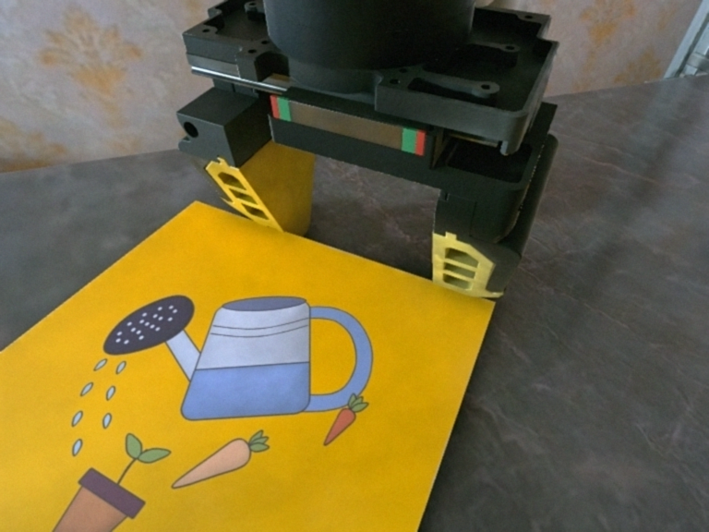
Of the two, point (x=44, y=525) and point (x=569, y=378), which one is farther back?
point (x=569, y=378)

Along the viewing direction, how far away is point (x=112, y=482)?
~11.6 cm

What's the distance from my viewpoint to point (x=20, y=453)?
~12.2 cm

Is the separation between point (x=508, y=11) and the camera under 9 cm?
no

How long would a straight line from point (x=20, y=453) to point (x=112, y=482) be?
~3.0 cm

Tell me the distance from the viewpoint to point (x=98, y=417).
~12.9 cm

